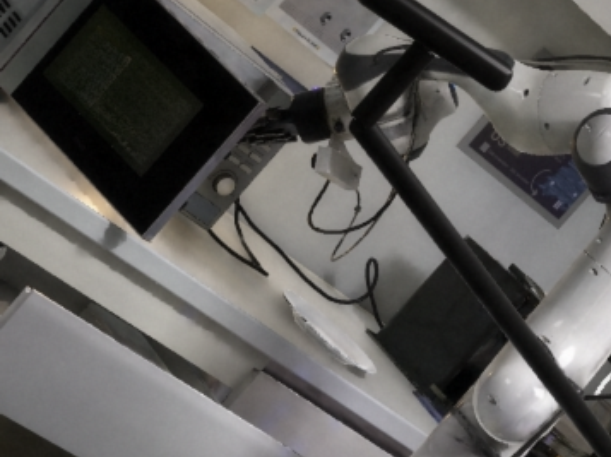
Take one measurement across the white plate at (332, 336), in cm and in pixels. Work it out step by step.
Real size ≈ 17.5 cm
Opposite edges: (282, 294), (369, 372)
Apparent size = √((369 - 282)² + (372 - 294)²) = 117 px
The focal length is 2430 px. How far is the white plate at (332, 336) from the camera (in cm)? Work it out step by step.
Distance = focal length × real size / apparent size = 2430 × 17.5 / 117 = 363.5 cm
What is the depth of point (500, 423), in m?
2.95
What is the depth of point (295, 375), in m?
3.54
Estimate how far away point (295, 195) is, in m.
4.09
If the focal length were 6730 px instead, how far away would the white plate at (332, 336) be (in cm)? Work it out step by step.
Distance = focal length × real size / apparent size = 6730 × 17.5 / 117 = 1006.6 cm
